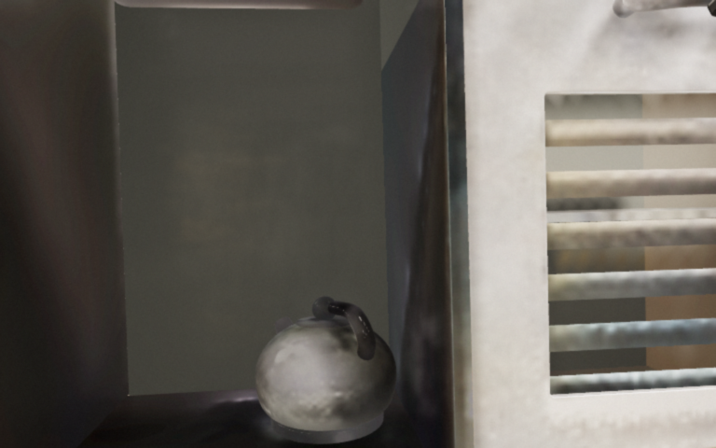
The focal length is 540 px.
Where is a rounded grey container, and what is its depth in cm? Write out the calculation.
Position in the image: (299, 376)
Opposite edges: (258, 398), (392, 354)
Span in the image = √((392 − 258)² + (398 − 354)²) = 141 px
Real span ≈ 11.9 cm
Depth = focal length × real span ÷ span in the image = 540 × 11.9 ÷ 141 = 45.6 cm
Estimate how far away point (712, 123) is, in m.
0.35
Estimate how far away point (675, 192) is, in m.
0.35
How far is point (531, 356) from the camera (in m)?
0.34
